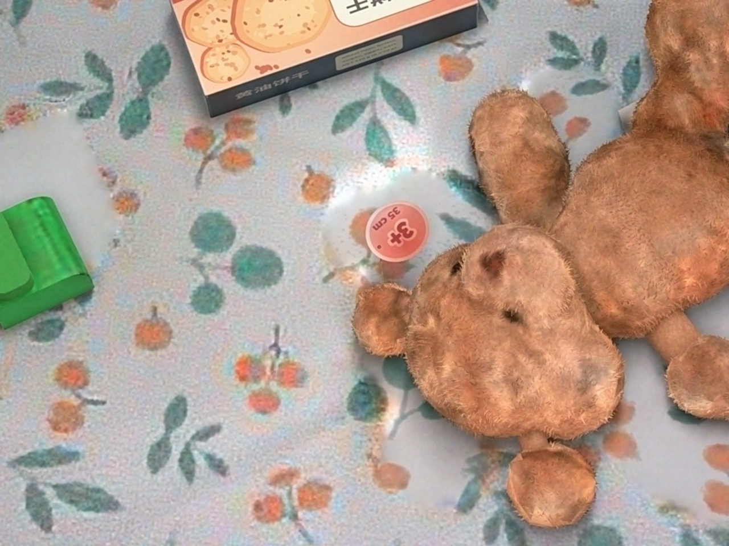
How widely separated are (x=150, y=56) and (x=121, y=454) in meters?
0.291

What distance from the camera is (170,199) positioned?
1.734 meters

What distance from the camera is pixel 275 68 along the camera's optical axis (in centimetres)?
171.2

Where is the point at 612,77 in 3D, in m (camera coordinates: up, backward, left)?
(0.137, -1.752, -0.173)

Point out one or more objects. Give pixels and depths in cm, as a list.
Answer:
- brown teddy bear (623,230): 162.9 cm

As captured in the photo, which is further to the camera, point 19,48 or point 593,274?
point 19,48

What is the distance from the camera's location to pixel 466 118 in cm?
174.6

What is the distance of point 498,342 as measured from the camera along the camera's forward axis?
158.7 centimetres

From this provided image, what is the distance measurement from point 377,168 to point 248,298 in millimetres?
130

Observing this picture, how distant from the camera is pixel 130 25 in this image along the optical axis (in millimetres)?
1778

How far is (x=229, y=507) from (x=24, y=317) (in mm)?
194

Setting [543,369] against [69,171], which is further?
[69,171]

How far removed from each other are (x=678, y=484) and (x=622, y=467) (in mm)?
38

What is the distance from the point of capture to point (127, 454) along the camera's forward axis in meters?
1.675

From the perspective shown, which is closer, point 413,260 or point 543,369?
point 543,369

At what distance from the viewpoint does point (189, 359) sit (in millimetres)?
1695

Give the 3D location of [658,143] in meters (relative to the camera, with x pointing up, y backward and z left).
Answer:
(0.086, -1.657, -0.195)

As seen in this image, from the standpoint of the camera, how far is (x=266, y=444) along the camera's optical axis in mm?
1674
